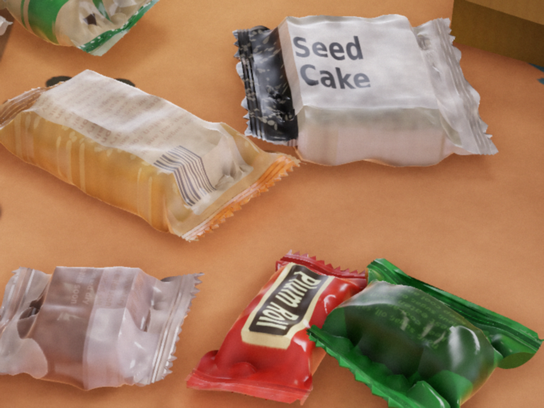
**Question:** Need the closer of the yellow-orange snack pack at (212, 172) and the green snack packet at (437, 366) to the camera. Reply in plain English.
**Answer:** Comparing the yellow-orange snack pack at (212, 172) and the green snack packet at (437, 366), the smaller distance from the camera belongs to the green snack packet.

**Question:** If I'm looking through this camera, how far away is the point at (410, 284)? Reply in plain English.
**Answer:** In camera coordinates, the point at (410, 284) has a depth of 40 cm.

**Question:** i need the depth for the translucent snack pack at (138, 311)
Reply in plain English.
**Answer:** Measured from the camera, the translucent snack pack at (138, 311) is 38 cm away.

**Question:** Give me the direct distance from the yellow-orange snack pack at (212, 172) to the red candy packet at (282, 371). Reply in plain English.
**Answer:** A string stretched from the yellow-orange snack pack at (212, 172) to the red candy packet at (282, 371) would measure 8 cm.

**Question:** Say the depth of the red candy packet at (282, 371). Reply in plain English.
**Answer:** Along the camera's viewing axis, the red candy packet at (282, 371) is 37 cm out.

